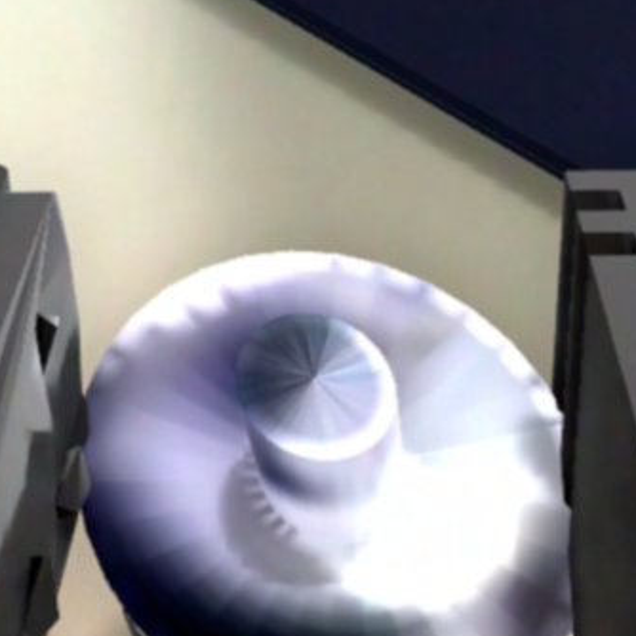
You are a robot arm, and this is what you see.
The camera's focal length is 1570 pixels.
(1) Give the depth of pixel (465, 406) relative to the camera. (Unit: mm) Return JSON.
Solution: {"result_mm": 69}
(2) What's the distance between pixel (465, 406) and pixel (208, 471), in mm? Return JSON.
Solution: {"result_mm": 12}
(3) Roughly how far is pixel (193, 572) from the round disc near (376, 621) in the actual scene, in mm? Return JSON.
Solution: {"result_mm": 8}
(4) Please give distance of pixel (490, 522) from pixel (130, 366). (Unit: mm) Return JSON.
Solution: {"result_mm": 18}
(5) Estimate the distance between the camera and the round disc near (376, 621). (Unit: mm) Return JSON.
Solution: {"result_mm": 64}
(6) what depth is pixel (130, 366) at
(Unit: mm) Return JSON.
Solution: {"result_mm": 71}
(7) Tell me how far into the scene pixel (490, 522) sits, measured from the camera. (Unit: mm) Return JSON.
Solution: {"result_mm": 66}
